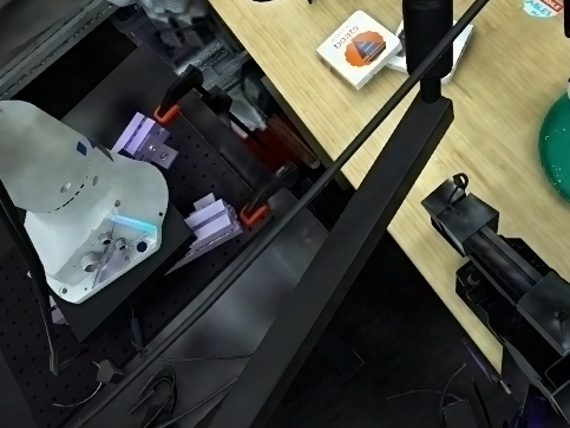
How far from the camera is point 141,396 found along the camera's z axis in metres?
0.75

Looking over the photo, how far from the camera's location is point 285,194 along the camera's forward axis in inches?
30.34

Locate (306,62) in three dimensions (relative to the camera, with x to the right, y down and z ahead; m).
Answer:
(0.033, -0.228, 0.767)

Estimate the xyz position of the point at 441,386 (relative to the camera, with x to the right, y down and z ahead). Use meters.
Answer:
(0.395, 0.432, 1.256)

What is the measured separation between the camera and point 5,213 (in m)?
0.31

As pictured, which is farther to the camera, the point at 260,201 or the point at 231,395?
the point at 260,201

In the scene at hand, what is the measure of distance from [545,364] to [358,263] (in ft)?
1.07

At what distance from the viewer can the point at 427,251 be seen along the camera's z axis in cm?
62.1

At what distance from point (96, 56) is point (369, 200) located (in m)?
1.76

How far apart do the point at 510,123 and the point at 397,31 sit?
0.687 ft

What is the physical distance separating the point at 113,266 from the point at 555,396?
0.56 metres

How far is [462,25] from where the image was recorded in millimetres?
196

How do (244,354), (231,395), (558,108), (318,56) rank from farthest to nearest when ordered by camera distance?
(318,56)
(244,354)
(558,108)
(231,395)

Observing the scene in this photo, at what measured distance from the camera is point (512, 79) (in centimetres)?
64.4

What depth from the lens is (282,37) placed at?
31.33 inches

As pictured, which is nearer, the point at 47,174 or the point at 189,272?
the point at 47,174

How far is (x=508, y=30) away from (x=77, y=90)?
1587mm

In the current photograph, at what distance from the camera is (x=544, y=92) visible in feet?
2.05

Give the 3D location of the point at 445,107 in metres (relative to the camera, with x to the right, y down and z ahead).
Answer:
(0.085, -0.056, 0.262)

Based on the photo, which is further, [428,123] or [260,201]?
[260,201]

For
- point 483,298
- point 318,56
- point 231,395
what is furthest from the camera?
point 318,56

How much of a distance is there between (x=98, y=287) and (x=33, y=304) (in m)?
0.18

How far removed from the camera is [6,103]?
0.57 metres
